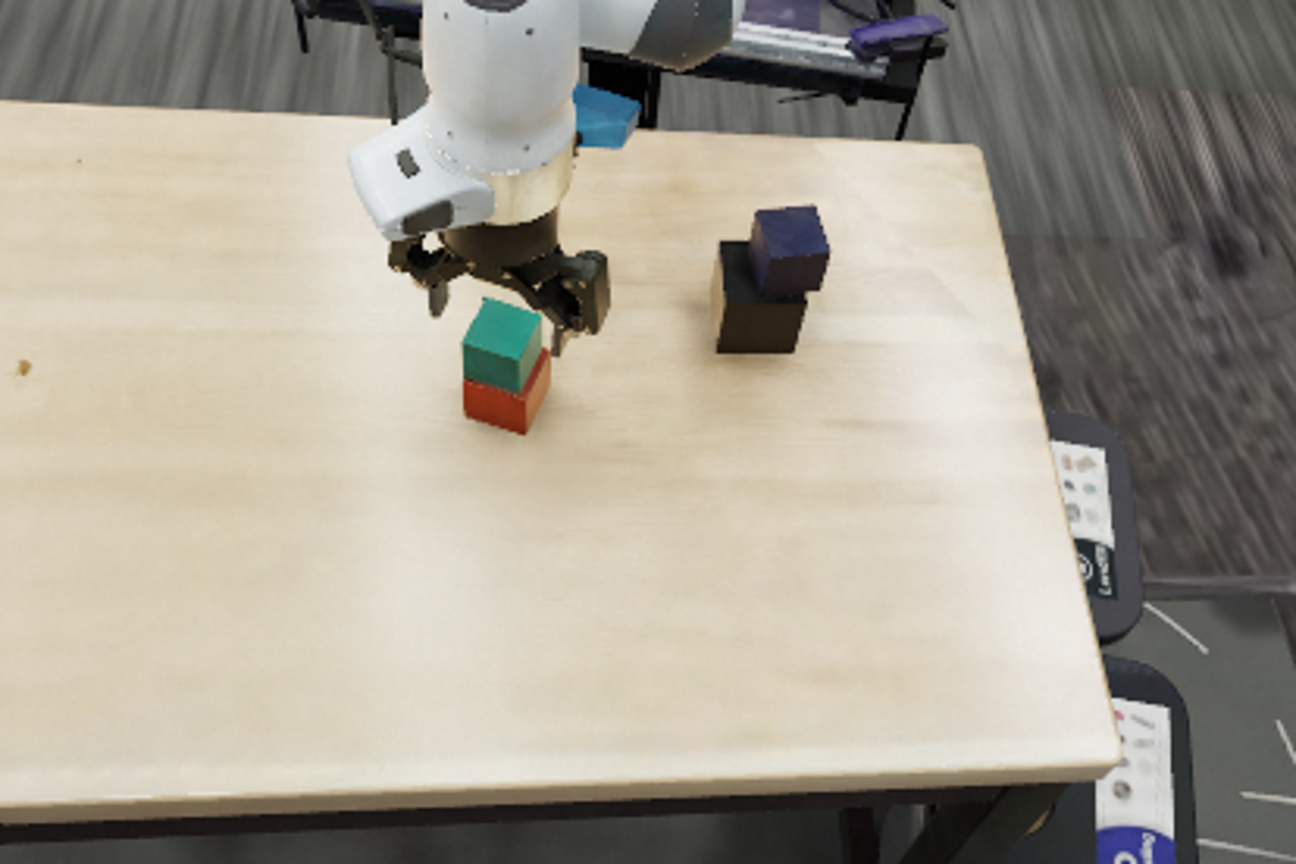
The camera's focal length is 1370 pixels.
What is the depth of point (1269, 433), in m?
2.41
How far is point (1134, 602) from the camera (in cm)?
156.8
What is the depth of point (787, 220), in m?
1.06
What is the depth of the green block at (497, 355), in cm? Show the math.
True span ≈ 6.1 cm
Endpoints: (488, 384), (514, 306)
Span in the image = √((514 - 488)² + (384 - 306)²) = 82 px
Distance from the camera = focal length × true span / span in the image = 1370 × 6.1 / 82 = 101.9 cm
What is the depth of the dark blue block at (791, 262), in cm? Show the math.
True span ≈ 6.9 cm
Endpoints: (784, 206), (795, 293)
Span in the image = √((795 - 784)² + (293 - 206)²) = 88 px
Distance from the camera = focal length × true span / span in the image = 1370 × 6.9 / 88 = 107.4 cm
